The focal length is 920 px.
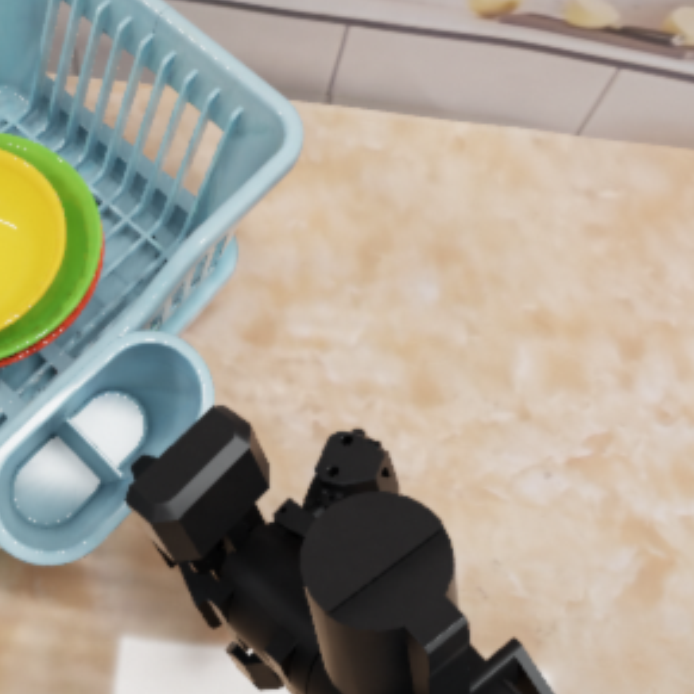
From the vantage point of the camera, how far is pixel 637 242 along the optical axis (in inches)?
32.49

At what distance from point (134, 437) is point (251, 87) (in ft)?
0.801

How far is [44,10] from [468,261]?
1.298ft

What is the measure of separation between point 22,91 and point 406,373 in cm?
37.5

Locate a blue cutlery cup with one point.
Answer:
(94,416)

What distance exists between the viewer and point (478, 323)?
762 mm

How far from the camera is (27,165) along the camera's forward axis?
1.916 ft

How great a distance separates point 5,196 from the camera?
603mm

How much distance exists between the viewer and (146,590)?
24.98 inches

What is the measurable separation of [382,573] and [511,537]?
37.6 cm

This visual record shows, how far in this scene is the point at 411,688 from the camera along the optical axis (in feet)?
1.185

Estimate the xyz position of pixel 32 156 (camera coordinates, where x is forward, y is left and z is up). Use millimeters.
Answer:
(601, 216, 131)

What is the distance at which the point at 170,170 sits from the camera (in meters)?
0.752

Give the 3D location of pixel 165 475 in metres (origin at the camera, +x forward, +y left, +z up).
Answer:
(0.403, 0.080, -0.054)

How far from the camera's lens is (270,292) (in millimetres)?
732
